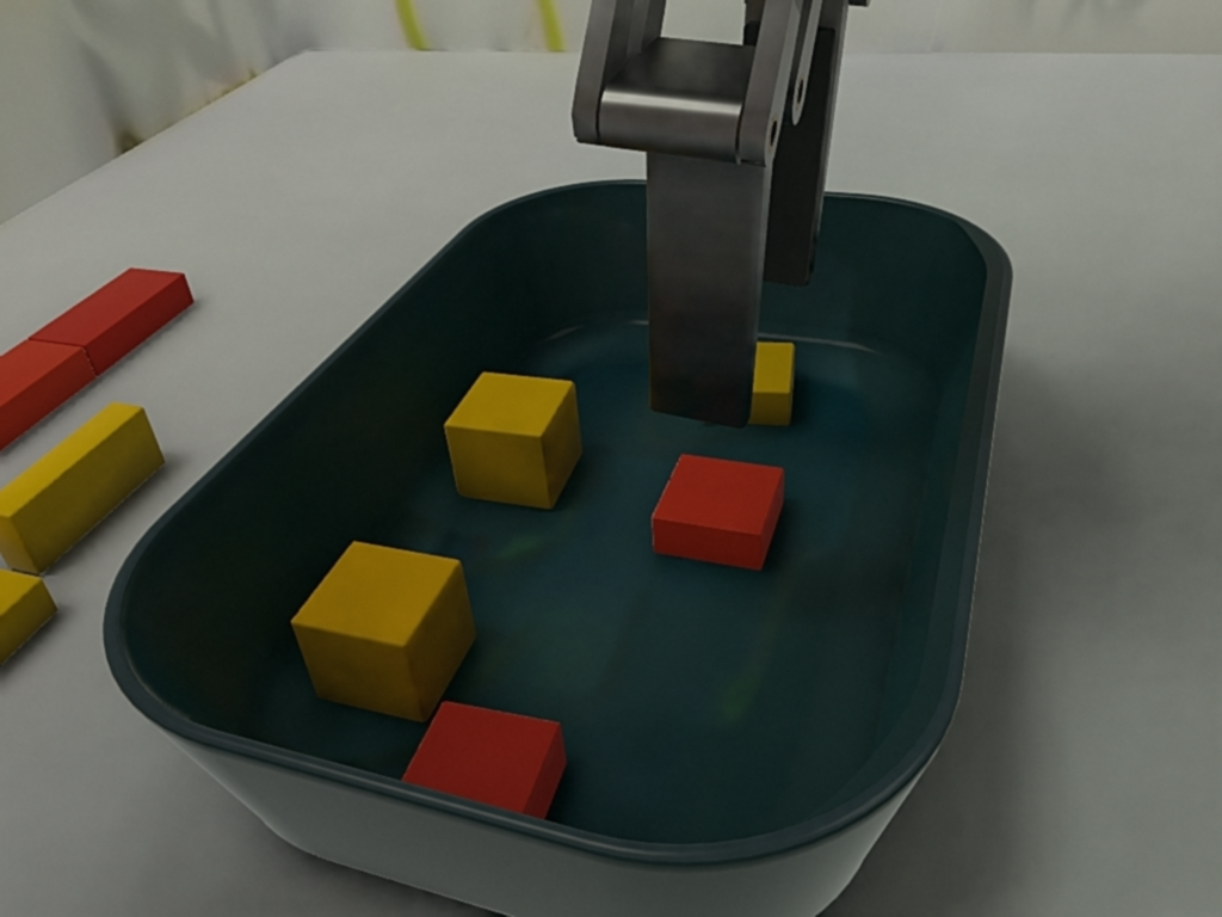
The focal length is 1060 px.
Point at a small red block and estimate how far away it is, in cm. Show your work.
Location: (736, 519)
Endpoints: (659, 500), (776, 520)
Apparent size = sqrt((776 - 659)^2 + (520 - 500)^2) = 119 px
Physical size ≈ 3.2 cm
Distance = focal length * physical size / apparent size = 1060 * 3.2 / 119 = 28.5 cm
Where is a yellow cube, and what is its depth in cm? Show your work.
Location: (413, 626)
Endpoints: (300, 608), (469, 648)
Apparent size = sqrt((469 - 300)^2 + (648 - 608)^2) = 174 px
Physical size ≈ 4.2 cm
Distance = focal length * physical size / apparent size = 1060 * 4.2 / 174 = 25.6 cm
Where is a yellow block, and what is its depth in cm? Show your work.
Location: (99, 472)
Endpoints: (46, 454), (104, 518)
Apparent size = sqrt((104 - 46)^2 + (518 - 454)^2) = 86 px
Physical size ≈ 2.5 cm
Distance = focal length * physical size / apparent size = 1060 * 2.5 / 86 = 30.8 cm
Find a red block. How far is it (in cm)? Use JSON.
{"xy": [102, 336], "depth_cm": 39.1}
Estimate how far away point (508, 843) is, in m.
0.167
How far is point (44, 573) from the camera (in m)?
0.304
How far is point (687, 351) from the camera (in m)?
0.217
